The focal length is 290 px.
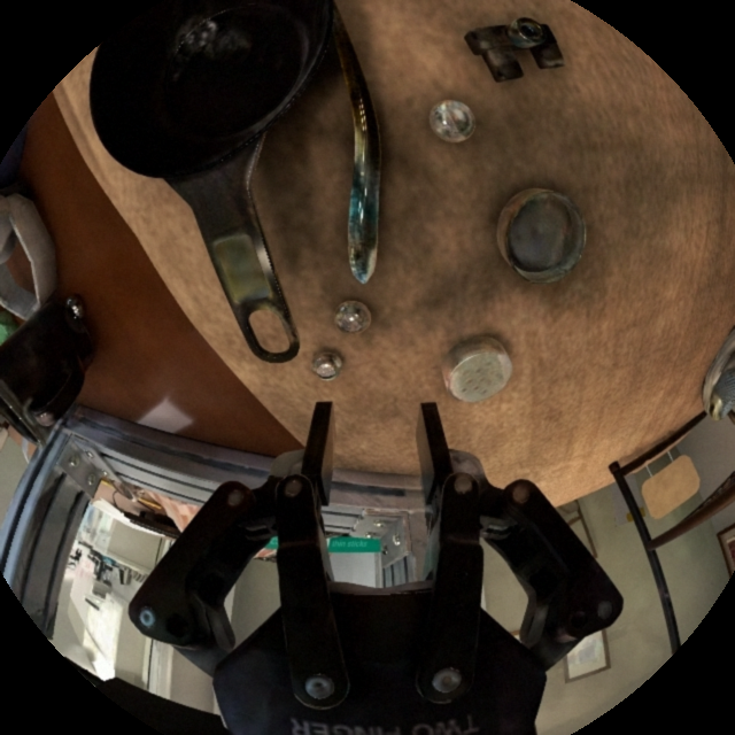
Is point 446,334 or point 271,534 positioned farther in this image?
point 446,334

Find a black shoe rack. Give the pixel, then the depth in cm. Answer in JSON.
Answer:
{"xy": [616, 469], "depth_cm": 28.4}

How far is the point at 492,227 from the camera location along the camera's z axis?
0.369ft

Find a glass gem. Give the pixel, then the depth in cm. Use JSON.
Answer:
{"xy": [329, 363], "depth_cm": 15.6}

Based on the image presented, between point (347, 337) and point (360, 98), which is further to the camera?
point (347, 337)

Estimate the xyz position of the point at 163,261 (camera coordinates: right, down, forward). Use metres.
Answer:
(-0.107, -0.056, 0.119)

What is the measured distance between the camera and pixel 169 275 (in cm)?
12.5

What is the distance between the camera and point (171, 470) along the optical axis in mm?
198

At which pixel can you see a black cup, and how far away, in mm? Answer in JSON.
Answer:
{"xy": [52, 355], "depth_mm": 108}

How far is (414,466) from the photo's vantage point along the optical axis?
249mm

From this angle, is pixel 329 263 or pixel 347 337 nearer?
pixel 329 263

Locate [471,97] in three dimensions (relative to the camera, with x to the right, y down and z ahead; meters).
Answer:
(0.041, -0.107, 0.073)

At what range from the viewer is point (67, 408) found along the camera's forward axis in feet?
0.337

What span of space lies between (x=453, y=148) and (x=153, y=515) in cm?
74.4

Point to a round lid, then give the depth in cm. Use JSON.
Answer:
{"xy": [546, 257], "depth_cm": 11.6}

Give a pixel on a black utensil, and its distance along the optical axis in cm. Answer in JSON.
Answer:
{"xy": [224, 87], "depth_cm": 6.4}

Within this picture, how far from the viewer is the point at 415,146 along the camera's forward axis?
90 mm

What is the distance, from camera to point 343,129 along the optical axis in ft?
0.281

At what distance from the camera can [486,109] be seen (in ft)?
0.250

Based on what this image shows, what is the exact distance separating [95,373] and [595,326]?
0.387 meters

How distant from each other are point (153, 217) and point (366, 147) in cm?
10.8

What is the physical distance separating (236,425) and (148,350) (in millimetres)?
90
